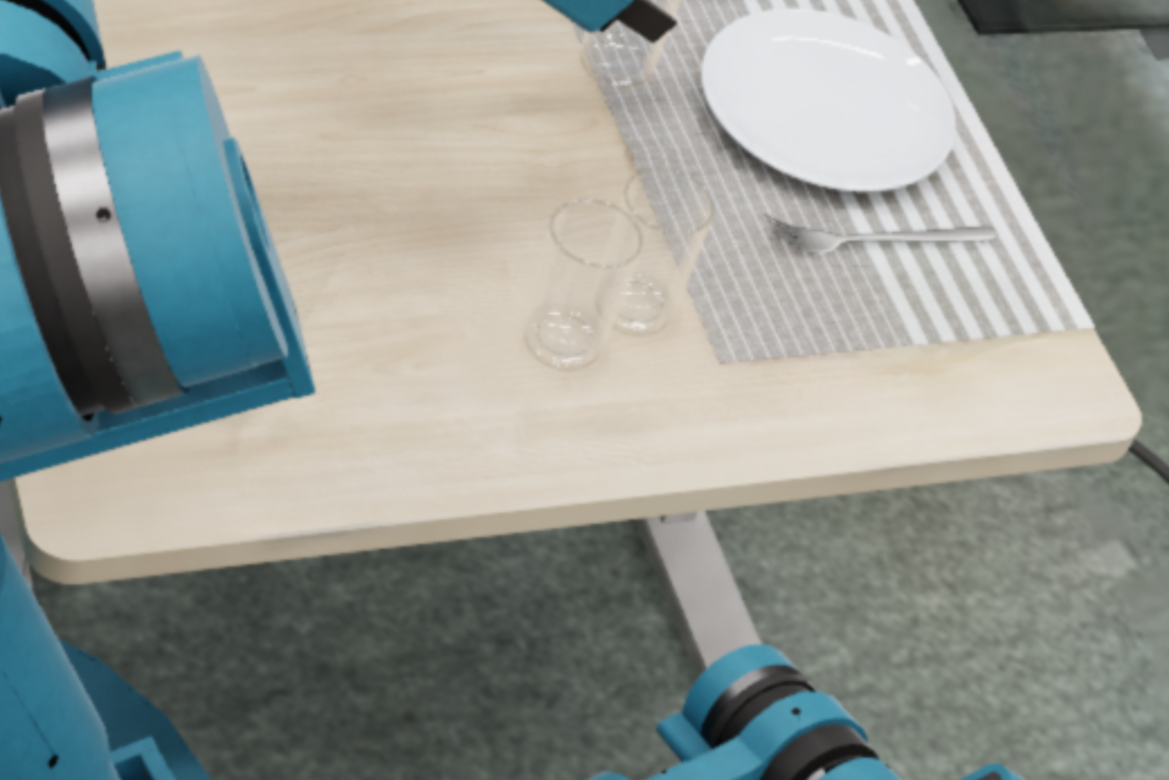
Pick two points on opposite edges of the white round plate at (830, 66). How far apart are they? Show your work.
Real size: about 20.4 cm
Opposite edges: (710, 41), (946, 158)
Size in pixels = sqrt((946 - 710)^2 + (158 - 41)^2) = 263 px
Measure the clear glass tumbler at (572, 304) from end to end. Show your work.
Real size: about 12.1 cm
Opposite edges: (551, 368), (606, 202)
Size in pixels = sqrt((606 - 551)^2 + (368 - 202)^2) = 175 px
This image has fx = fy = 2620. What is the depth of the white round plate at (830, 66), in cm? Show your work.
Depth = focal length * real size / size in pixels = 2620 * 20.4 / 263 = 203.2 cm
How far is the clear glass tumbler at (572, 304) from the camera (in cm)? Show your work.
Depth = focal length * real size / size in pixels = 2620 * 12.1 / 175 = 181.2 cm
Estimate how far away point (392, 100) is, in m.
1.937
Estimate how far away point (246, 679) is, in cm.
229.4
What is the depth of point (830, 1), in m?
2.125
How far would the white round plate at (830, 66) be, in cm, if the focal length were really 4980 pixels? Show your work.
Depth = focal length * real size / size in pixels = 4980 * 20.4 / 263 = 386.3 cm
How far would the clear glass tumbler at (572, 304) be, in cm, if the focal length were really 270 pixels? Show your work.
Depth = focal length * real size / size in pixels = 270 * 12.1 / 175 = 18.7 cm
